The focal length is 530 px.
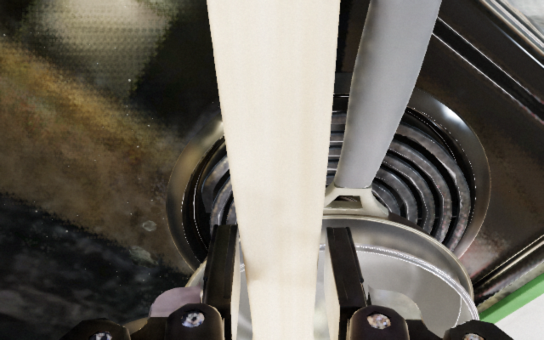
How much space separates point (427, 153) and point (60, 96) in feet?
0.851

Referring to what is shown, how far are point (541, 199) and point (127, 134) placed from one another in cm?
30.0

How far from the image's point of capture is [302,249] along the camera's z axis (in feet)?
0.486

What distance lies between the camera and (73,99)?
33.3cm

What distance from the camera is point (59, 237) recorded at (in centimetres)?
40.5

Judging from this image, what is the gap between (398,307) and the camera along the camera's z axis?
0.124 meters

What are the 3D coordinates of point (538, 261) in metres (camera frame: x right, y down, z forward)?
(0.211, 0.072, 0.423)

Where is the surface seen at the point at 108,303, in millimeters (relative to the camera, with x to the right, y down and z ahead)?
(-139, 114, 454)

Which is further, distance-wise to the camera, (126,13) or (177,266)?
(177,266)

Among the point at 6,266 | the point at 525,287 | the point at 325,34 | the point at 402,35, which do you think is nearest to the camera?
the point at 325,34

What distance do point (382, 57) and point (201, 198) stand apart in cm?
22.0

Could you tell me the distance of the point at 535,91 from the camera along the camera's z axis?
0.329m

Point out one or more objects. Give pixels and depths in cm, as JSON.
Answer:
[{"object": "grey frying pan", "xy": [366, 130], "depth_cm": 25.1}, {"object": "stove burner coil", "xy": [394, 162], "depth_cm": 35.1}, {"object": "wooden utensil", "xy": [284, 136], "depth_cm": 12.3}]

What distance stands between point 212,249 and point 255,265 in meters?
0.016

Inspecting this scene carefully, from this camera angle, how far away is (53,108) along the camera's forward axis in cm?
33.7

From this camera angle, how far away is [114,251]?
416 mm

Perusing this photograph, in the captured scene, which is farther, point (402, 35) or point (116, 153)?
point (116, 153)

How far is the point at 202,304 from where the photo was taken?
4.58 inches
